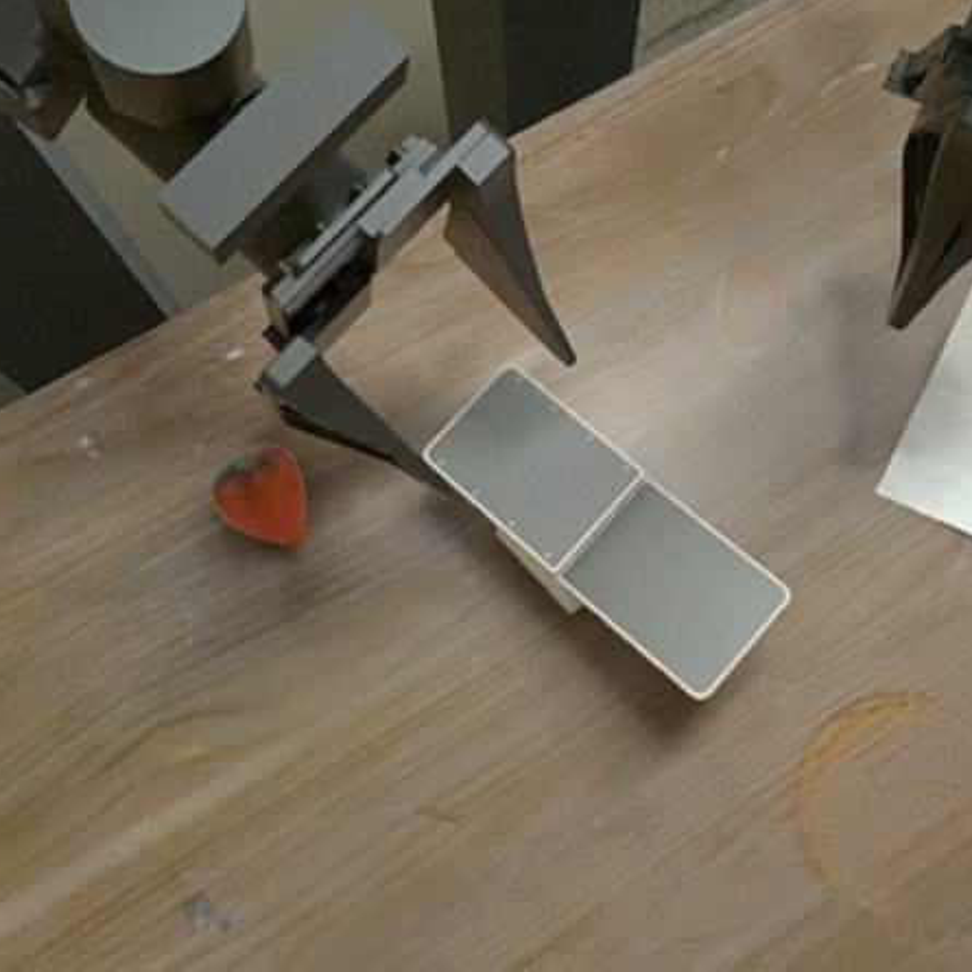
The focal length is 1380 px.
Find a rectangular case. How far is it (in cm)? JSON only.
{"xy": [632, 577], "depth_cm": 59.8}
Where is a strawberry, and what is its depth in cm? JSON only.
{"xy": [245, 486], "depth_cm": 64.0}
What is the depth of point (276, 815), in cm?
63.4
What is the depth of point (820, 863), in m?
0.620
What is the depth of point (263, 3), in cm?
177.2
